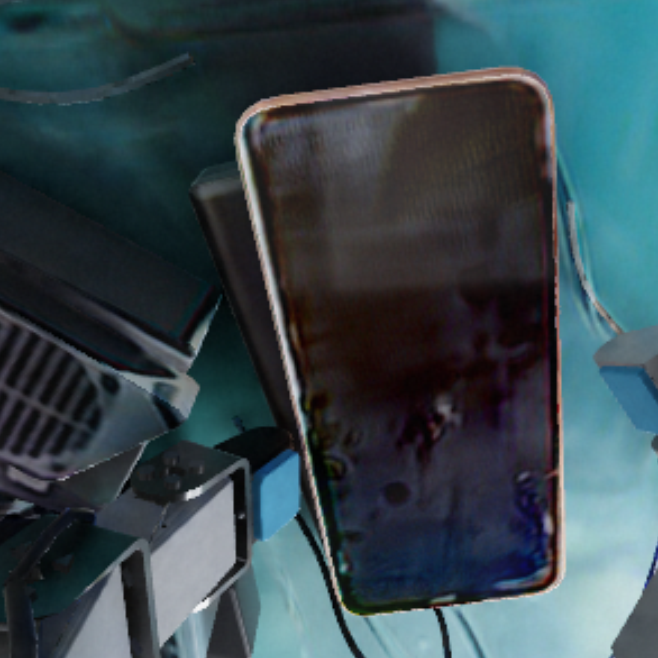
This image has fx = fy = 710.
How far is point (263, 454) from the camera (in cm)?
19.1
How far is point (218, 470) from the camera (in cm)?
17.2
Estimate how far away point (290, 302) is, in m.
0.184
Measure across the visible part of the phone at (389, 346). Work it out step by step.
Actual span ≈ 7.5 cm
Endpoints: (283, 360), (559, 326)
Span in pixels = √((559 - 283)² + (360 - 326)²) = 278 px
